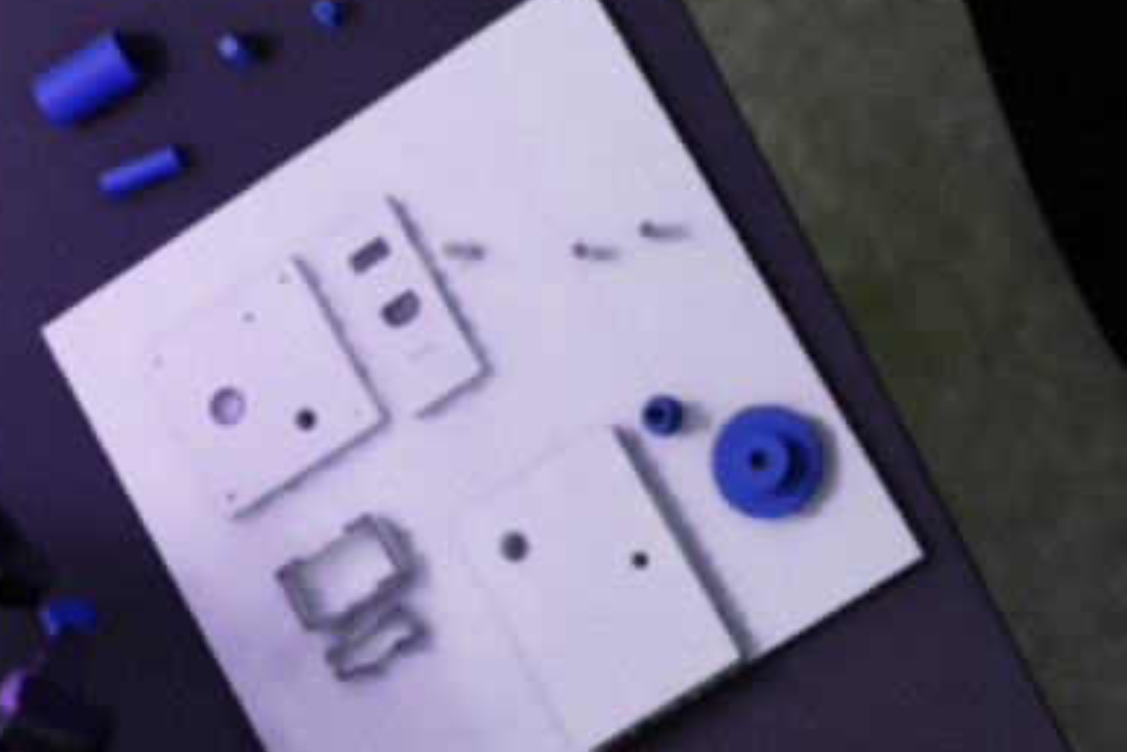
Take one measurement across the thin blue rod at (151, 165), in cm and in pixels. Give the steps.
Actual size: about 5.2 cm
Edges: (102, 186), (184, 152)
Apparent size = sqrt((184 - 102)^2 + (186 - 152)^2) = 89 px
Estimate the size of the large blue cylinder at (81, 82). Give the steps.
Actual size: about 6.6 cm
Edges: (41, 108), (137, 47)
Apparent size = sqrt((137 - 41)^2 + (108 - 47)^2) = 114 px
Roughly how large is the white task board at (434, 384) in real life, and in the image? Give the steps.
Actual size: about 38.4 cm
Edges: (300, 155), (638, 731)
Apparent size = sqrt((638 - 300)^2 + (731 - 155)^2) = 668 px
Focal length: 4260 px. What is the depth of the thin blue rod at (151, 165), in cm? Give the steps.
Distance = focal length * actual size / apparent size = 4260 * 5.2 / 89 = 248.9 cm
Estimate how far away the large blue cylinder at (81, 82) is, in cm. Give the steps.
Distance = focal length * actual size / apparent size = 4260 * 6.6 / 114 = 246.6 cm
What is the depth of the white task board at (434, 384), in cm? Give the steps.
Distance = focal length * actual size / apparent size = 4260 * 38.4 / 668 = 244.9 cm
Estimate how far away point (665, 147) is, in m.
2.352
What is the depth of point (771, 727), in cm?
231.6
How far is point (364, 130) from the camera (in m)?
2.418
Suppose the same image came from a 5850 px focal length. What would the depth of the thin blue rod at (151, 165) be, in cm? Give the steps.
Distance = focal length * actual size / apparent size = 5850 * 5.2 / 89 = 341.8 cm
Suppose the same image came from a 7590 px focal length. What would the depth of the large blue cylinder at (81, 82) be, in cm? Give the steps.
Distance = focal length * actual size / apparent size = 7590 * 6.6 / 114 = 439.4 cm
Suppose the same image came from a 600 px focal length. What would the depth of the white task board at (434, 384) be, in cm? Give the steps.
Distance = focal length * actual size / apparent size = 600 * 38.4 / 668 = 34.5 cm
